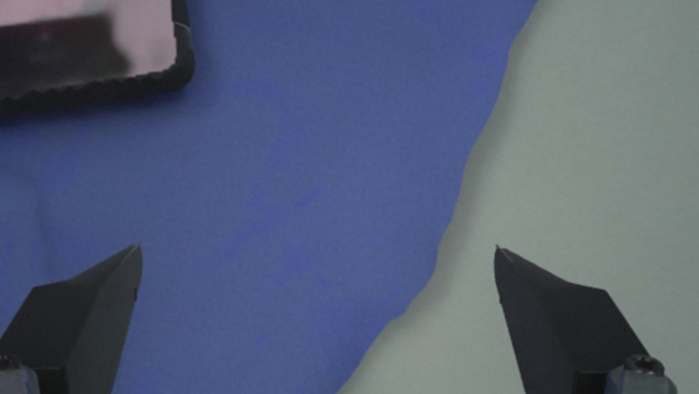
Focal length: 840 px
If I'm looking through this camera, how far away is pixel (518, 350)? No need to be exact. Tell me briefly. Somewhere near 16 centimeters.
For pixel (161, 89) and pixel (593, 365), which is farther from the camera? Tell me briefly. pixel (161, 89)
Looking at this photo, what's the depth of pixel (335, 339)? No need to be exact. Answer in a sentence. The camera is 25 centimeters from pixel (335, 339).
